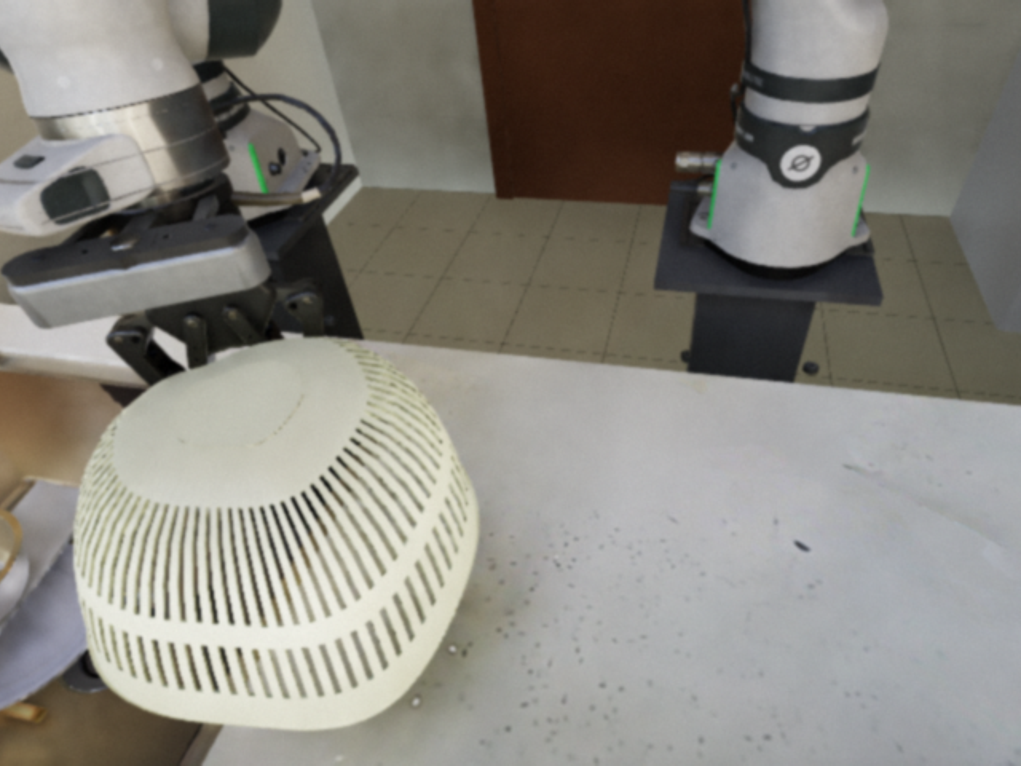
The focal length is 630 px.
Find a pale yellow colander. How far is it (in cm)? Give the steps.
Location: (308, 409)
Opposite edges: (275, 340), (275, 729)
Size in the image = 729 - 340 = 389 px
Physical size ~ 20.9 cm
Depth = focal length * physical size / size in the image = 630 * 20.9 / 389 = 33.8 cm
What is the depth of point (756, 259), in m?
0.661
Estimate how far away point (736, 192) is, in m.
0.651
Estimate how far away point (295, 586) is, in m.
0.303
